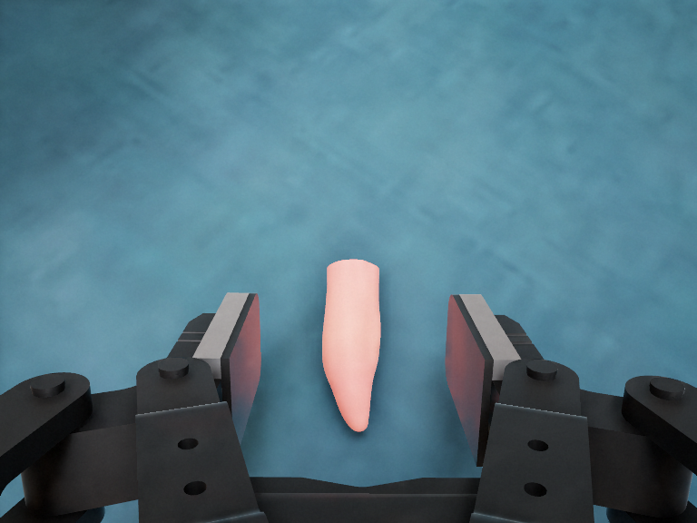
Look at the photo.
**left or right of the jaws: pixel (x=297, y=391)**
left

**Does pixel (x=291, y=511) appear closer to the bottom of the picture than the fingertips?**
yes

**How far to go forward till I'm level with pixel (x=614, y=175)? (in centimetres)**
8.2

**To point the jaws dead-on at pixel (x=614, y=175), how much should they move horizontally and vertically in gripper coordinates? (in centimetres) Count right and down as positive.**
+8.9, -2.3

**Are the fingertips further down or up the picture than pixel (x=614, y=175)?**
down

